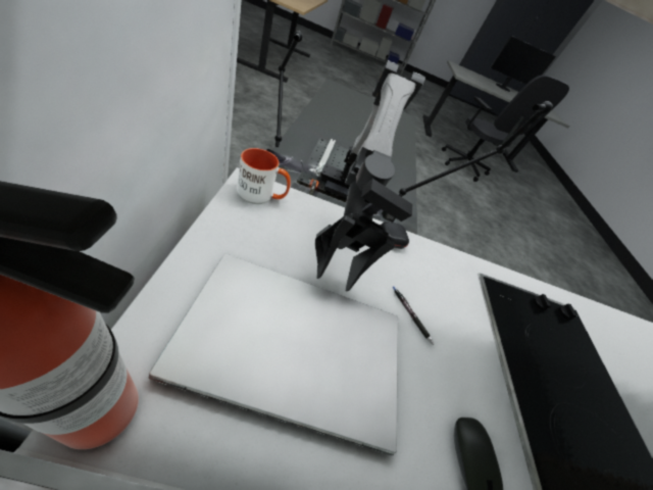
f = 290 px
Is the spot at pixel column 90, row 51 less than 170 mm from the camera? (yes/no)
no
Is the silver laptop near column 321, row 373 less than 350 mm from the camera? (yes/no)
no
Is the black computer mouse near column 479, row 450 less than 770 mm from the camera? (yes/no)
yes
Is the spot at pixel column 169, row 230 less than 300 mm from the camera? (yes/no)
no
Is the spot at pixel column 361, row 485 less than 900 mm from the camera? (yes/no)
yes
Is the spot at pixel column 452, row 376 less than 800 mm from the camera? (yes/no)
yes
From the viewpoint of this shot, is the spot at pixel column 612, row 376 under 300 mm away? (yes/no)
no
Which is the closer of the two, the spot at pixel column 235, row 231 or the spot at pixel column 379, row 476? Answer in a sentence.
The spot at pixel column 379, row 476 is nearer the lens.
